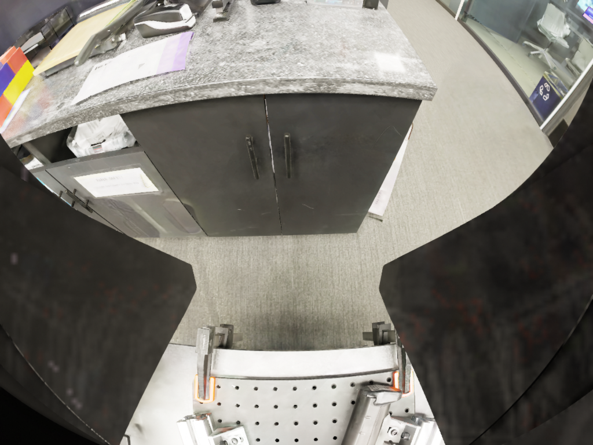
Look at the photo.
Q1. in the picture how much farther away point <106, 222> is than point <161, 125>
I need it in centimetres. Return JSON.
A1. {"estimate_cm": 43.6}

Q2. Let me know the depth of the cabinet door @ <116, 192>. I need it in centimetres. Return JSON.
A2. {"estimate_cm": 73.5}

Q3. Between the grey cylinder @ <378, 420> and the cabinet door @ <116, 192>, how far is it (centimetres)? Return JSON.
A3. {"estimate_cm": 89.3}

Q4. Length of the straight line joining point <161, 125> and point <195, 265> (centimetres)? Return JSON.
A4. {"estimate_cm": 78.9}

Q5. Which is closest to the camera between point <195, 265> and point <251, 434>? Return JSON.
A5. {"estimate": "point <251, 434>"}

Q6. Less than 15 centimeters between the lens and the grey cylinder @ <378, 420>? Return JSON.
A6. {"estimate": false}

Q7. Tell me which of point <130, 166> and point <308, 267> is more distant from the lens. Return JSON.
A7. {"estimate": "point <308, 267>"}

